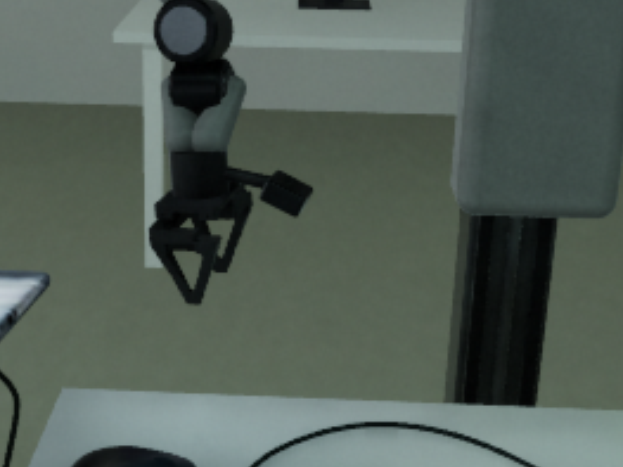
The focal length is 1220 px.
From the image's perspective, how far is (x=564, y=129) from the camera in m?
1.27

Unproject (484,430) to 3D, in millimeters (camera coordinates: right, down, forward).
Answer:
(170, 195, 1212)

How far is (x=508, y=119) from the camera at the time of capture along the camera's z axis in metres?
1.27

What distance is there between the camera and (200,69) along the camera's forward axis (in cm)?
116.8

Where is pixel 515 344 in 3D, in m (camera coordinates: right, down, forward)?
(0.246, 0.136, 1.496)

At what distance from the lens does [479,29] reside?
124.6cm

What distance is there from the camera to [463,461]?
1.15 metres

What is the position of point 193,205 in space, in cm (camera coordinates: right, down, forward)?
(-11.3, -2.7, 115.3)

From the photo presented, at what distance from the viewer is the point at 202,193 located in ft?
3.83

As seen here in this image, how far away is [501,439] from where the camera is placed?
1195 mm

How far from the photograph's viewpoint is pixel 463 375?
1.51 metres

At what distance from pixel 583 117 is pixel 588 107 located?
1.1cm

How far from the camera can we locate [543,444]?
1190 millimetres
